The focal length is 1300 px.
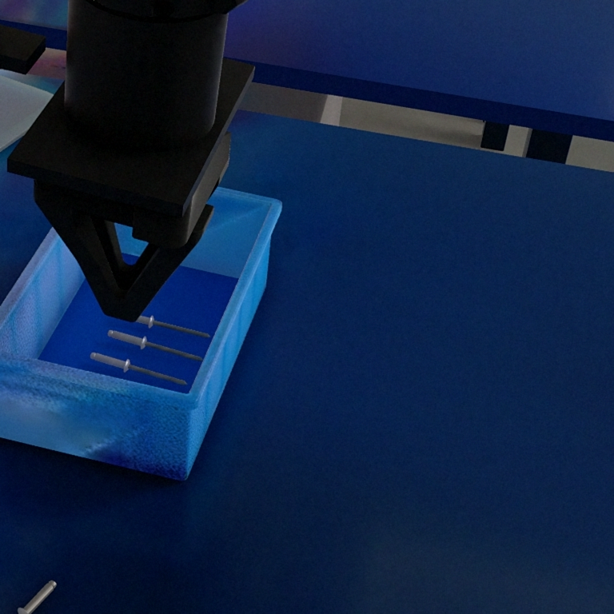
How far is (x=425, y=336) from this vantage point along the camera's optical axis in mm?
637

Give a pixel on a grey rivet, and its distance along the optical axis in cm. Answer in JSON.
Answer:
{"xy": [40, 596], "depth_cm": 49.2}

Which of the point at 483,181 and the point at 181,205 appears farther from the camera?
the point at 483,181

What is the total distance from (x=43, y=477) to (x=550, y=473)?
8.67 inches

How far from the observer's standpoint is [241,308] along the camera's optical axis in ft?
1.947

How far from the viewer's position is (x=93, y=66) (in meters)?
0.456

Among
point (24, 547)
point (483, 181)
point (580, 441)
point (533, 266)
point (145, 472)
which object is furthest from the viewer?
point (483, 181)

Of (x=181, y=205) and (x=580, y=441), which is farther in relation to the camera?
(x=580, y=441)

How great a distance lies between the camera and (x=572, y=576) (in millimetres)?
532

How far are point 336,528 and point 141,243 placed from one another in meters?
0.194

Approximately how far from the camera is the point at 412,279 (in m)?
0.670

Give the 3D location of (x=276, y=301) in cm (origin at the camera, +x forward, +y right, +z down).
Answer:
(64.6, -1.5, -0.3)

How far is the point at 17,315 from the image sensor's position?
21.93 inches

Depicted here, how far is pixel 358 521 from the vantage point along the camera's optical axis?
54.3 centimetres

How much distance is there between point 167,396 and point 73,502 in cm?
6.4

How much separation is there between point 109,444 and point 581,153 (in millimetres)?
1753

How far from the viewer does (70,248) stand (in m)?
0.523

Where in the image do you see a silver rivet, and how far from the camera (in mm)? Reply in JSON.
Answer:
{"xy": [136, 340], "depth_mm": 603}

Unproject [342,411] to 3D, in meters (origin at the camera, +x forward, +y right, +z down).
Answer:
(0.592, 0.016, 0.048)
